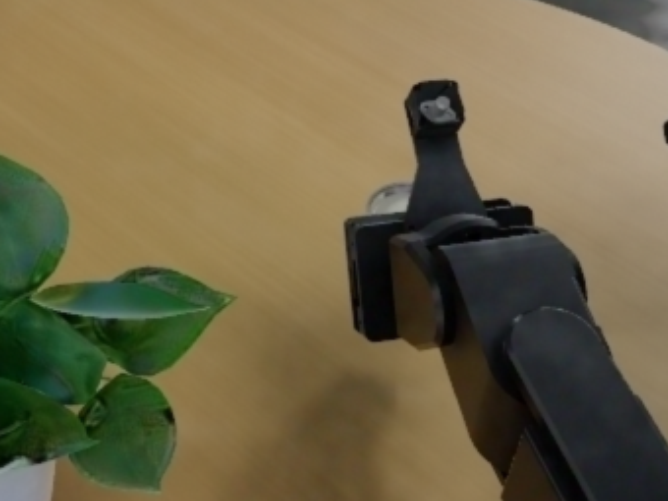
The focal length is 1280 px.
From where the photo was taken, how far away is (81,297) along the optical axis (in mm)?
610

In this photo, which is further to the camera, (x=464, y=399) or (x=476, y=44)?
(x=476, y=44)

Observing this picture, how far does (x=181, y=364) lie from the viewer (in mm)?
829

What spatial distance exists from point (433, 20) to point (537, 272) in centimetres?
57.7

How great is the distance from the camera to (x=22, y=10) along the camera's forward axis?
1.129m

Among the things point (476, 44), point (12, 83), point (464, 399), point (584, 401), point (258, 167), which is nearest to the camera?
point (584, 401)

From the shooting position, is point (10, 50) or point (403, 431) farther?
point (10, 50)

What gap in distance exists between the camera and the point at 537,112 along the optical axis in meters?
1.048

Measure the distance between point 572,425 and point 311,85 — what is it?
1.887 ft

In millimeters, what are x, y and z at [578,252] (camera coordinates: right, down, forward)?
(175, 1, 927)

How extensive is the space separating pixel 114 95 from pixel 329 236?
24.2 cm

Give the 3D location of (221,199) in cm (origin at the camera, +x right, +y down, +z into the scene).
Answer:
(-8.5, -3.8, 95.2)

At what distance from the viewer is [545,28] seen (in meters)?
1.141

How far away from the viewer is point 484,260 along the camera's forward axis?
61.0cm

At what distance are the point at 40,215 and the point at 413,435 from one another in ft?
0.964

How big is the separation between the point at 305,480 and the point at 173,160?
0.319 m

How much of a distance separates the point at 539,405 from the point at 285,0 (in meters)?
0.689

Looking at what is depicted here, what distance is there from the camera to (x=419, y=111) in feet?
2.239

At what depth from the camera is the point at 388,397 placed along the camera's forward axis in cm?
81.7

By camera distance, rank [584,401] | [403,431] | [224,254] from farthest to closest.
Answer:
[224,254], [403,431], [584,401]

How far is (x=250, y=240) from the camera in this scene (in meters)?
0.920

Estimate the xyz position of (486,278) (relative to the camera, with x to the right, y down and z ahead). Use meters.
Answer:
(0.071, 0.013, 0.603)

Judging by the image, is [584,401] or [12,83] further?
[12,83]
